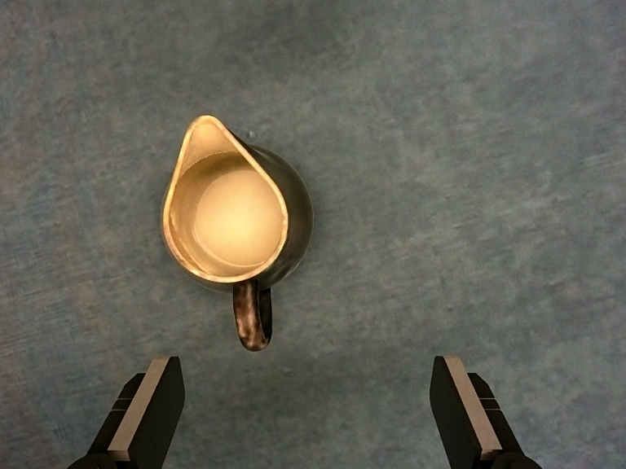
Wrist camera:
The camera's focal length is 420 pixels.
pixel [35, 17] observed depth	0.266 m
depth to the black pitcher located at [249, 189]	0.270 m
pixel [573, 137] observed depth	0.275 m
depth reading for pixel [434, 245]	0.277 m
far object pixel [321, 275] vs pixel [515, 464]	Pixel [321, 275]
